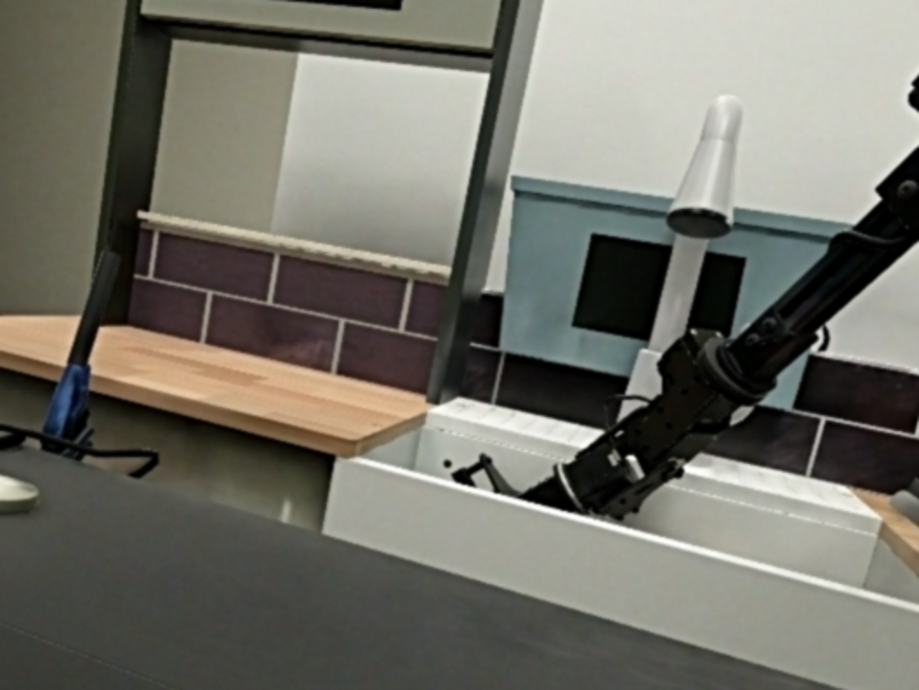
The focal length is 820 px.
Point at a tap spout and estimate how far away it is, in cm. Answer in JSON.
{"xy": [707, 212], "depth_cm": 50.2}
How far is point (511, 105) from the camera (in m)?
0.675
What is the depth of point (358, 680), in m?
0.262
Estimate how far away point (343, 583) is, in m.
0.339
